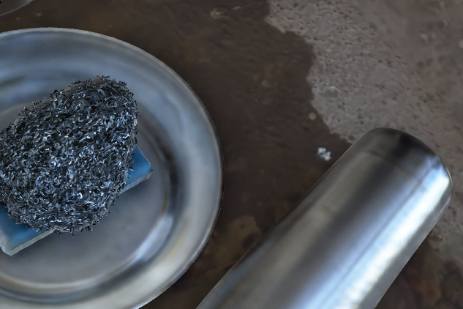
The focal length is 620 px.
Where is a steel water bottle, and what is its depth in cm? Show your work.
Position in the image: (321, 261)
Edges: (288, 210), (380, 300)
Size in pixels = sqrt((380 - 288)^2 + (300 - 210)^2) = 129 px
Real size: about 6.4 cm
Depth = focal length * real size / size in pixels = 620 * 6.4 / 129 = 30.8 cm
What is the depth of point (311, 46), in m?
0.434
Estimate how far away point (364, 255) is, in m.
0.301
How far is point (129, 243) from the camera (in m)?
0.345
